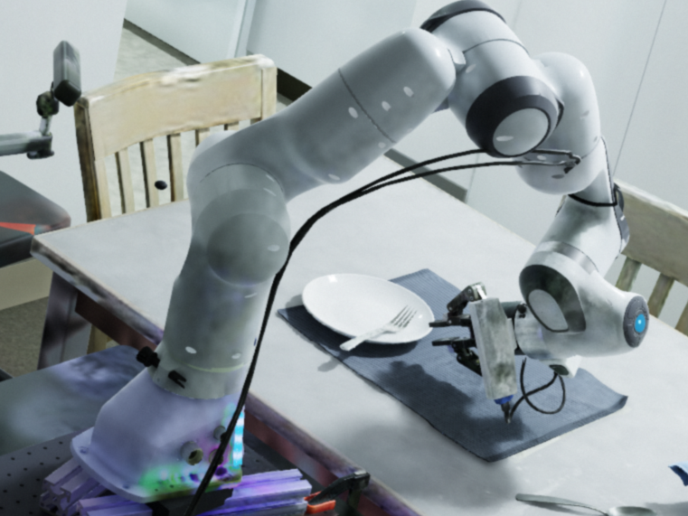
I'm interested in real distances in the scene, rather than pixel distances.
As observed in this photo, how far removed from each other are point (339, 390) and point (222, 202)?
0.597 m

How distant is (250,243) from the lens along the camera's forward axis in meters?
2.340

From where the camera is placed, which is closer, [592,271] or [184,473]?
[184,473]

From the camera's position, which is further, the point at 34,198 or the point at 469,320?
the point at 34,198

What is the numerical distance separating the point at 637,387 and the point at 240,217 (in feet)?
3.116

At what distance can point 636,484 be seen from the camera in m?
2.839

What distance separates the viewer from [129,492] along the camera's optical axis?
247.3 cm

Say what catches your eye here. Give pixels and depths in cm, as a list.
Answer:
- fork (355, 341): 295.4 cm
- spoon (643, 511): 275.8 cm
- chair (98, 118): 325.9 cm

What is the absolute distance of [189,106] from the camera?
134.79 inches

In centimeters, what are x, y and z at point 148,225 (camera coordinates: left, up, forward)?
(29.8, 5.0, 321.0)

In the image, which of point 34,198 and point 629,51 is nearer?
point 34,198

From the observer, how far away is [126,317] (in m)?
2.986

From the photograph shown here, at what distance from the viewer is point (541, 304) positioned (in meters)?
2.726

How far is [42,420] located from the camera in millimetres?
2720

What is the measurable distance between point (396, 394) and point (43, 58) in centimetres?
153.1

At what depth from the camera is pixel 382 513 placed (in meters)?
2.765

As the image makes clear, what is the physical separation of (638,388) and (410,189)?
0.627m

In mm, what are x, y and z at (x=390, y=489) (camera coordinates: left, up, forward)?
(-59, -297, 2702)
